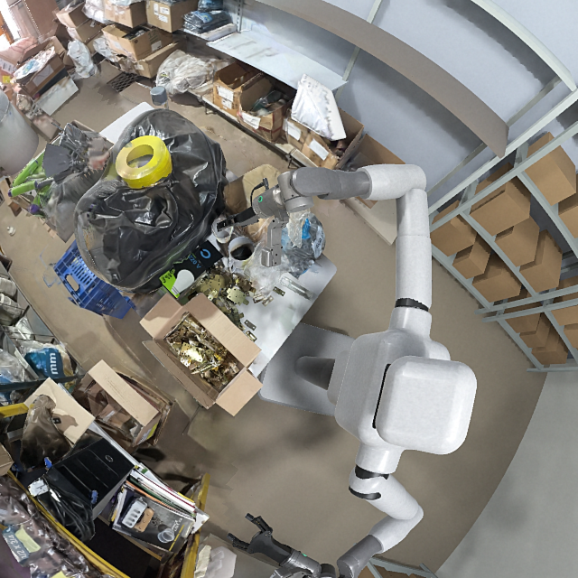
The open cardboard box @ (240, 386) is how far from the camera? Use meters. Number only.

0.752

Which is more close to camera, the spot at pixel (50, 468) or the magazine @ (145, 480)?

spot at pixel (50, 468)

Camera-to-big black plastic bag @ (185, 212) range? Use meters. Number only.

0.713

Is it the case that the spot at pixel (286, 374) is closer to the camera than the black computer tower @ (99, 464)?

No.

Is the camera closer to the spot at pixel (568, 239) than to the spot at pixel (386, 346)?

No.

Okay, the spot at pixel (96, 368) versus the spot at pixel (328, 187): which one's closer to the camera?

spot at pixel (328, 187)

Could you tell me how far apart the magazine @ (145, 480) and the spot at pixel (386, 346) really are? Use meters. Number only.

1.087

